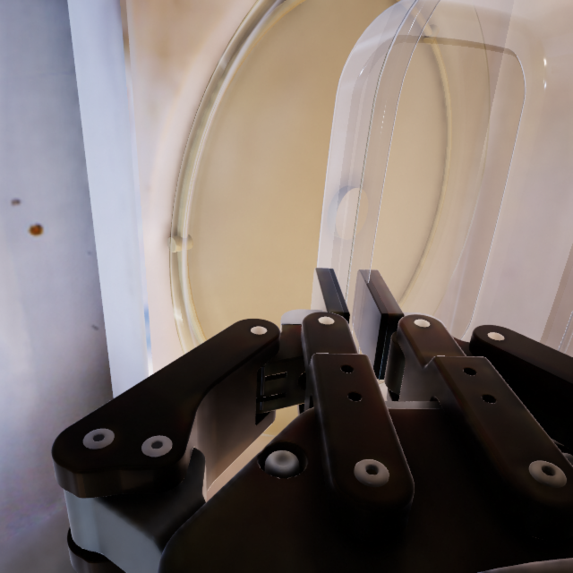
Relative to the camera, is the point at <215, 477> nearer than the point at <113, 210>? True or false?
Answer: true
Taking depth into account, what's the distance between the point at <215, 477> and the point at <341, 475>?
Answer: Around 46 mm, point to point.
Looking at this photo, what's the depth of the point at <140, 320>?
Answer: Its depth is about 193 mm.
Are the camera and the point at <215, 382> separated by more than 60 mm? True or false?
Answer: true
distance camera the point at <107, 566>
Answer: 83 mm, roughly.
How far is the point at <215, 382> to the point at <140, 320>?
Answer: approx 106 mm
